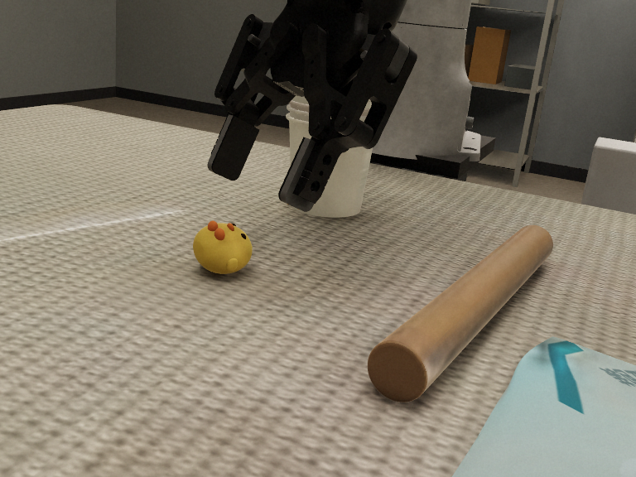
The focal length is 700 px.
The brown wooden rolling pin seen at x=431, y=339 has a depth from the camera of 315 millimetres.
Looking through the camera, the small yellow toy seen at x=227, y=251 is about 414 millimetres away.
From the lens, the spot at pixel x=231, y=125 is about 440 millimetres away.
